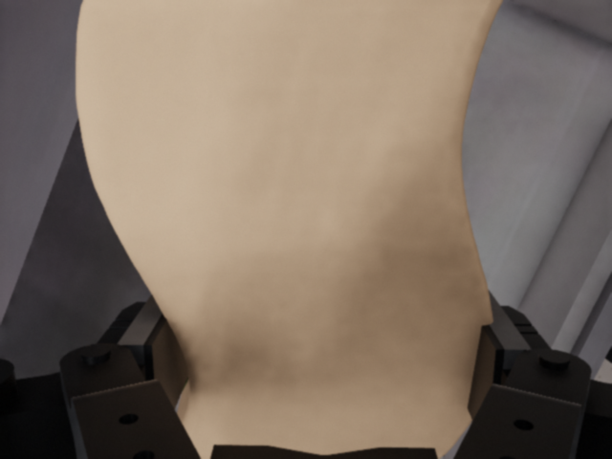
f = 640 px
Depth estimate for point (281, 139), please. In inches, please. Approximately 4.2 in.
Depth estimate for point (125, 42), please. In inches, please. Approximately 3.9 in.
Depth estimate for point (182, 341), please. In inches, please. Approximately 5.2 in.
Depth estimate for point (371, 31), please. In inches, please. Approximately 3.8 in.
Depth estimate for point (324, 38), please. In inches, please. Approximately 3.9 in.
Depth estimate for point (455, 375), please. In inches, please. Approximately 5.3 in.
